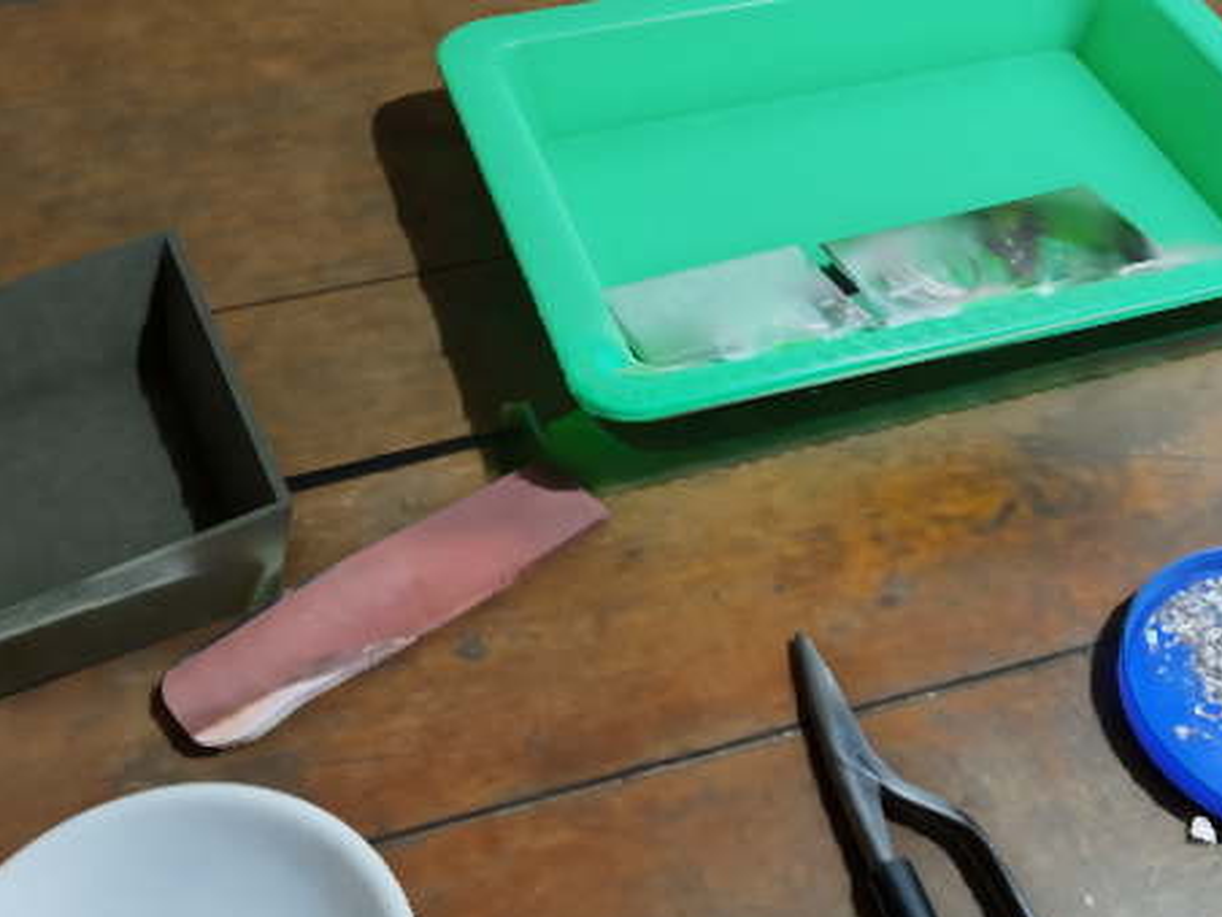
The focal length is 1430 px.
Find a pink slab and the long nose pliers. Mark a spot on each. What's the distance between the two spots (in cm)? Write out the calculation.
Pink slab: at (331, 626), depth ≈ 35.9 cm
Long nose pliers: at (831, 718), depth ≈ 34.8 cm
Offset across the image ≈ 12.6 cm
Depth offset = 35.9 - 34.8 = 1.1 cm
Total distance = √(offset across the image² + depth offset²) = √(12.6² + 1.1²) = 12.6 cm
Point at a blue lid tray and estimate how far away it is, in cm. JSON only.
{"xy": [1153, 712], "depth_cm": 35.7}
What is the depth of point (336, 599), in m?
0.36
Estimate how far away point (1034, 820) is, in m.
0.34
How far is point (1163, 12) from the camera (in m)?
0.50
